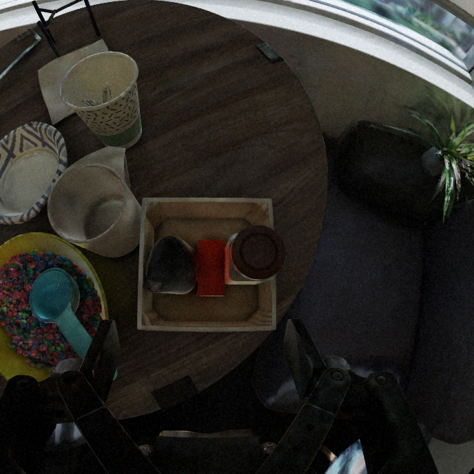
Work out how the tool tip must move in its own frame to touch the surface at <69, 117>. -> In the tool frame, the offset from the fingertips to the surface at <69, 117> is 19.5 centimeters to the left, 13.2 centimeters up and 29.7 centimeters forward.
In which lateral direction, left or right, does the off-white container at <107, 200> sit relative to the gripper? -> Left!
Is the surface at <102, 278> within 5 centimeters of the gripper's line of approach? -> no
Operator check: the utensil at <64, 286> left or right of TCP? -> I'd say left.
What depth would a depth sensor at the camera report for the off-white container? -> It's roughly 33.9 centimeters from the lens.
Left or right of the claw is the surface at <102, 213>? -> That's left.
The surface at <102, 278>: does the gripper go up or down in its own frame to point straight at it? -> In the gripper's own frame, pointing straight at the surface at <102, 278> requires the gripper to move down.
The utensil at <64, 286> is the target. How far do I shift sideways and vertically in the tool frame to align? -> Go 15.6 centimeters to the left and 6.7 centimeters down.
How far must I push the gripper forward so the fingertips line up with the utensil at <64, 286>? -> Around 14.2 centimeters to go.
